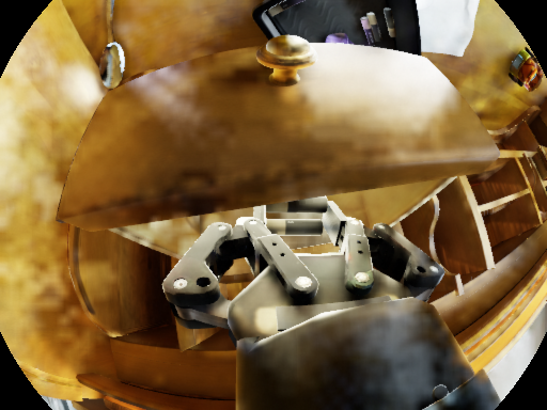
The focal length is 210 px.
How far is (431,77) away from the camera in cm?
7.4

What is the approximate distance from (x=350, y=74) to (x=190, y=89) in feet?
0.22

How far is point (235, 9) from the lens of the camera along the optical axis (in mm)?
156

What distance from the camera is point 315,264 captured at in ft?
0.31

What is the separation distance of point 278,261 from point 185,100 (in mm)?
75

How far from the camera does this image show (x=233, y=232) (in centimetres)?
12.3

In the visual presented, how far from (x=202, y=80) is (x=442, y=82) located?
123 mm

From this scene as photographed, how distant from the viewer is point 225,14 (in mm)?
160

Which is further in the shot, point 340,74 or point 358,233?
point 358,233

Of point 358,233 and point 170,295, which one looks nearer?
point 170,295

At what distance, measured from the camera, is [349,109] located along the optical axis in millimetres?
61

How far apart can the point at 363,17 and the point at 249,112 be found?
9.73 inches

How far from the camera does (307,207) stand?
0.16 meters

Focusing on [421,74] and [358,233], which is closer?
[421,74]

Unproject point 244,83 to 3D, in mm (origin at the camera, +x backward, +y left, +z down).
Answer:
(-68, 11, -46)

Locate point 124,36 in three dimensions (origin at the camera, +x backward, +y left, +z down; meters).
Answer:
(-0.144, 0.180, -0.203)

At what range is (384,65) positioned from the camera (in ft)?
0.24
